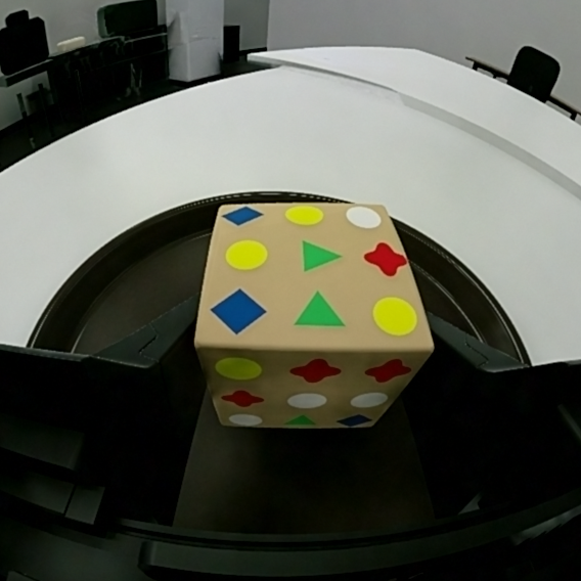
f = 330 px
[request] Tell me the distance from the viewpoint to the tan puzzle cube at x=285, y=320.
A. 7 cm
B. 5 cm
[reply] A
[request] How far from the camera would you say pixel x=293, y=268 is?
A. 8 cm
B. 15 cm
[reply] A
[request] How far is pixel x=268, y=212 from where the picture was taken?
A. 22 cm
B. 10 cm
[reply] B
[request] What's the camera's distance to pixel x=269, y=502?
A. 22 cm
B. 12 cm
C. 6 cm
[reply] B
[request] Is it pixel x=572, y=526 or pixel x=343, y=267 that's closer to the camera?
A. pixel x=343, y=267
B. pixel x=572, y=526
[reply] B
